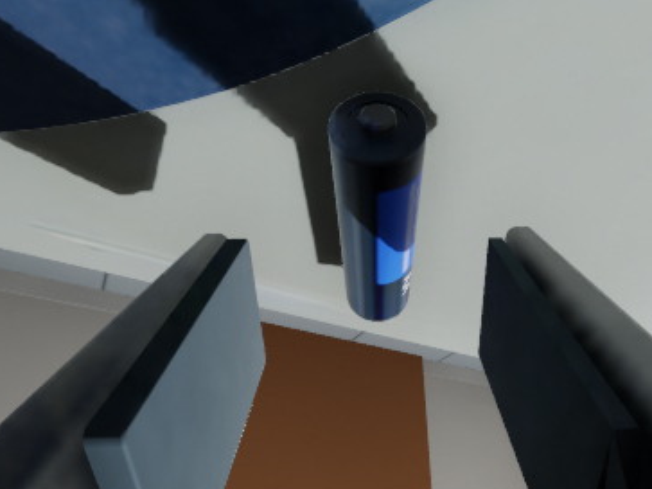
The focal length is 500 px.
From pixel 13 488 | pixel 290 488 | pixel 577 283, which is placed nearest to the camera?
pixel 13 488

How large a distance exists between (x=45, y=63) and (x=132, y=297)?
1764mm

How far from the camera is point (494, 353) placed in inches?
2.65

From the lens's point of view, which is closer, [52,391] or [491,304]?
[52,391]

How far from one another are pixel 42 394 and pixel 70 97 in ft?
0.17

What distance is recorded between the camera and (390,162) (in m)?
0.07

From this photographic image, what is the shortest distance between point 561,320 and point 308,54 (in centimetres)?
4.8

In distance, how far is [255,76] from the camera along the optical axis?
0.07m

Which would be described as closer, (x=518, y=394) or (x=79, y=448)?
(x=79, y=448)

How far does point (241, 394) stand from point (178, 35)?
0.05 meters

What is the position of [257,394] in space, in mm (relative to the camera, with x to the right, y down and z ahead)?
(-226, 527, 1696)

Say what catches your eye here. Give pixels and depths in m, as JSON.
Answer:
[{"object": "battery", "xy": [374, 250], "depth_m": 0.086}]

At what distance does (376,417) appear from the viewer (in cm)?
183.8

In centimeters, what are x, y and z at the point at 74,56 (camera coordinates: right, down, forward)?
(-3.2, -2.4, 7.4)

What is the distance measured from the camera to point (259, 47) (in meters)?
0.07

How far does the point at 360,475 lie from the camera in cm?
168.6

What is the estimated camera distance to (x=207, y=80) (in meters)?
0.08

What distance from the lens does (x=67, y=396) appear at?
39 mm
